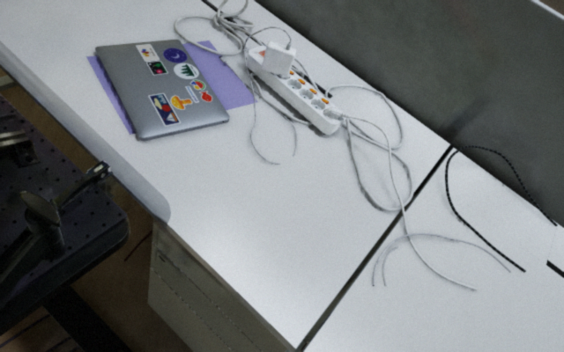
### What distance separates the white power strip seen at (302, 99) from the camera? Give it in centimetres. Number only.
97.0

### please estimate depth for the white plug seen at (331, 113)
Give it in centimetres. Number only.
95.1

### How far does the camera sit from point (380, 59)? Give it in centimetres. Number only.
112.1

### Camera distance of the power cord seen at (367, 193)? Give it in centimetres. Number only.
89.1

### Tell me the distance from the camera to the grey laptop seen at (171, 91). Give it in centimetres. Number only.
89.9

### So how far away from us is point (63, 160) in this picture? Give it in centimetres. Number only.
69.0

